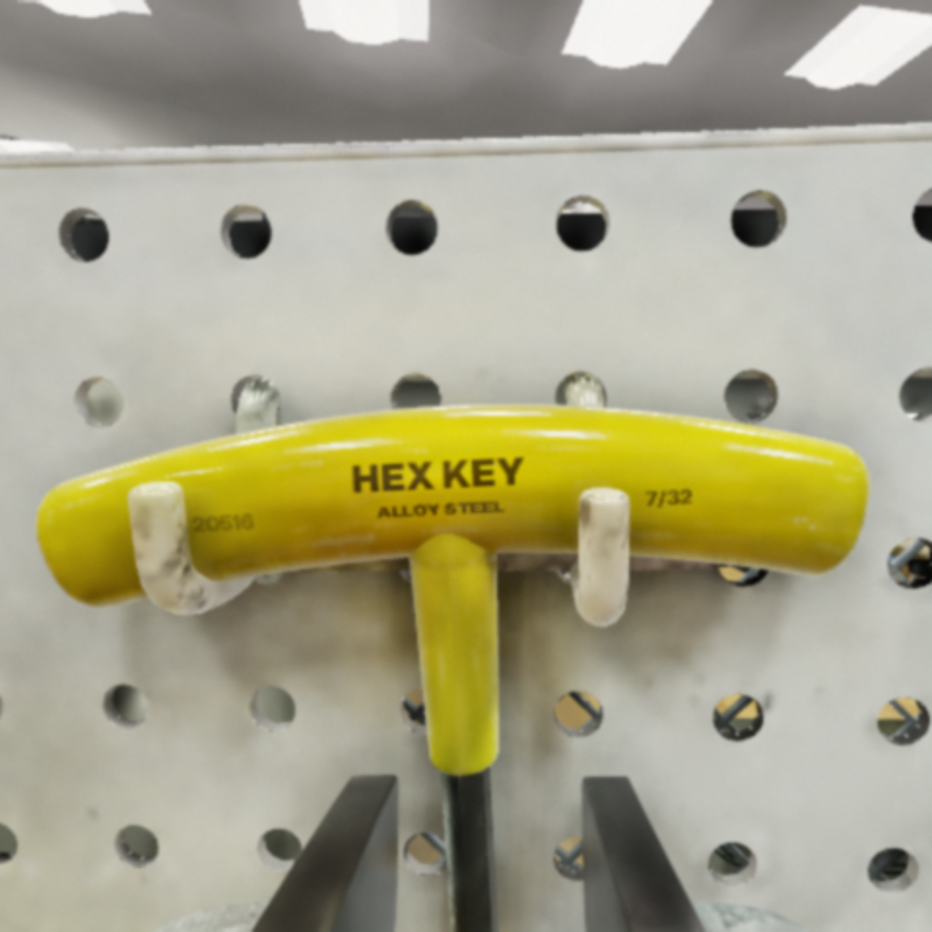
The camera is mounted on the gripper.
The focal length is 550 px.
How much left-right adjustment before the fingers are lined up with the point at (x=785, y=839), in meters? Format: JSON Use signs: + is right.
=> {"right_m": 0.05}
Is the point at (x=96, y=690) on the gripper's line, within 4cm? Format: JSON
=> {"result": false}
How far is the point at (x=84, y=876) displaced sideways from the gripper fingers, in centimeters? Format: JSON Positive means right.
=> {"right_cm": -7}
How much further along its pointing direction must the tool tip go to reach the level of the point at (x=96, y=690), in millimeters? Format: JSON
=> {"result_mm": 7}
